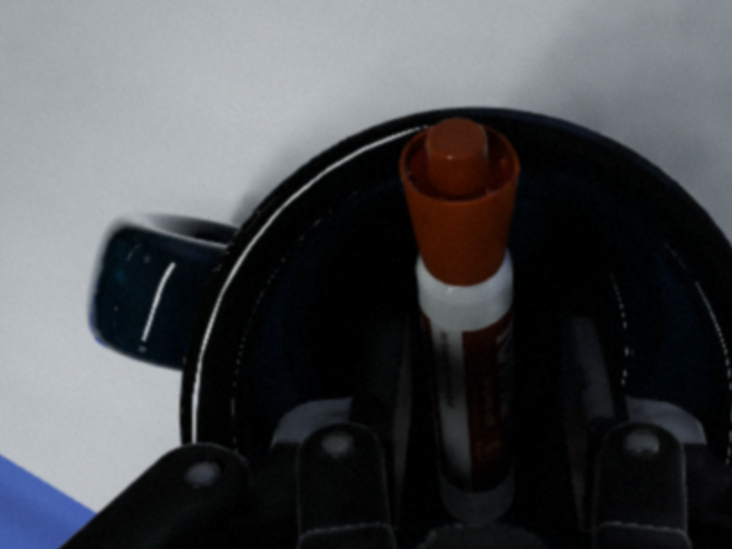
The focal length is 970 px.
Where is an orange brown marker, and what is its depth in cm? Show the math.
Pixel: (479, 371)
Opposite edges: (430, 388), (512, 386)
Apparent size = sqrt((512 - 430)**2 + (388 - 386)**2) = 82 px
True size ~ 1.6 cm
Distance from the camera = focal length * true size / apparent size = 970 * 1.6 / 82 = 18.9 cm
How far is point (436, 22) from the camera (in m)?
0.259
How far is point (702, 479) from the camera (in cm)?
14.3
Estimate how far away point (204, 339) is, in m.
0.166
